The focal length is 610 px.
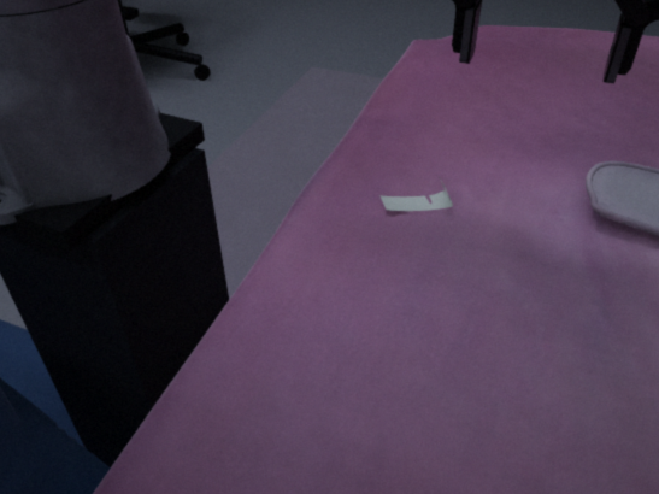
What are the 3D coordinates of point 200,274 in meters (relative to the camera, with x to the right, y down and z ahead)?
(-0.125, 0.026, 0.592)

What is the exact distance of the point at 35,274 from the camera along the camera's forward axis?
516mm

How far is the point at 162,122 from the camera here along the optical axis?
54.4 centimetres

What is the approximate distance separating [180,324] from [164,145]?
0.582 feet

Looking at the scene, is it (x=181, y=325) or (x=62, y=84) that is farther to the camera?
(x=181, y=325)

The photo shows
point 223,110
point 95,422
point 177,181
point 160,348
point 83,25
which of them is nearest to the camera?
point 83,25

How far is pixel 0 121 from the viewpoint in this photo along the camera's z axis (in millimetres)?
407

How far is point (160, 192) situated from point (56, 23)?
0.153m

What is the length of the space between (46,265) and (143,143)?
0.433ft

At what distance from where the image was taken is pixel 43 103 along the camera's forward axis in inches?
16.21

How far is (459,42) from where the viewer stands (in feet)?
1.350

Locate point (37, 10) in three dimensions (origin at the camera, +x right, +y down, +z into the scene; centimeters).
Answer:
(-18.3, -14.8, 37.8)

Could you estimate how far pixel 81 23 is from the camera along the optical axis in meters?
0.399

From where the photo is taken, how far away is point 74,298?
0.511m

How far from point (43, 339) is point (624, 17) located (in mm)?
553

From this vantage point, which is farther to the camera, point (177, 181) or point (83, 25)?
point (177, 181)

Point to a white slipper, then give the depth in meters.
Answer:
[646, 198], 0.452 meters

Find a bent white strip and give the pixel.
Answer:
[442,200]

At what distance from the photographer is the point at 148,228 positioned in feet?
1.632
